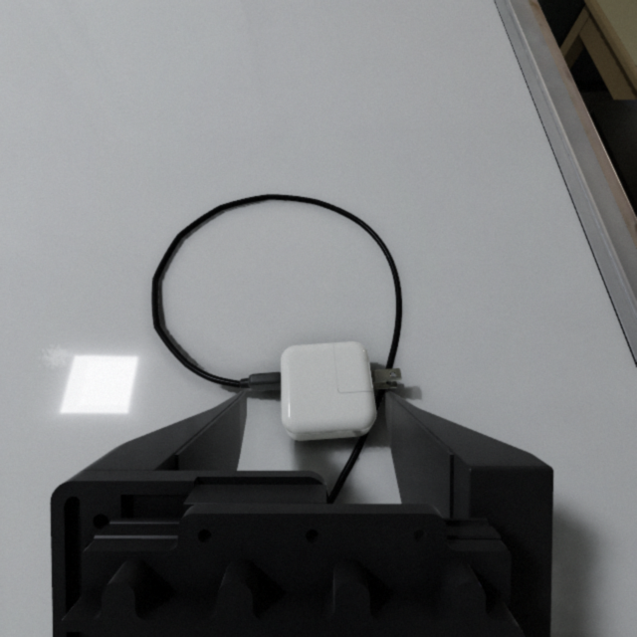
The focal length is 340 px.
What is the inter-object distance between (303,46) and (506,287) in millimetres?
292

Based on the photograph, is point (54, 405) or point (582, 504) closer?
point (582, 504)

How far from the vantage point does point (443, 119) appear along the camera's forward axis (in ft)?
0.926

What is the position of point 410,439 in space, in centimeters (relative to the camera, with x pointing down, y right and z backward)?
(4.3, 3.3, -12.2)

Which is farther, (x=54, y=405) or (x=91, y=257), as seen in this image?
(x=91, y=257)

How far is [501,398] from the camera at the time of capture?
0.191m

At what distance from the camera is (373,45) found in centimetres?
32.5

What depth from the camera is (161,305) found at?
218 millimetres

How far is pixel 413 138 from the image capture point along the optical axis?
274 millimetres

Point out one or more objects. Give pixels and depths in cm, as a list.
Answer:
- black charger cable [220, 207]: 24.4 cm
- white charger [322, 377]: 16.9 cm

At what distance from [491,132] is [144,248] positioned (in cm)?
27.8

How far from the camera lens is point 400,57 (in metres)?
0.317

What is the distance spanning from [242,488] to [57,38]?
46.1cm

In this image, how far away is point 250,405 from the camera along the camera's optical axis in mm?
192

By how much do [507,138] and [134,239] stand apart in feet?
0.953

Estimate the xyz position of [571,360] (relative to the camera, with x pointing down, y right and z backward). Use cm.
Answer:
(2.4, 14.6, -19.9)

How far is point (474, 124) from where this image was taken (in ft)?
0.915

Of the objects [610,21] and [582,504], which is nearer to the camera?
[582,504]
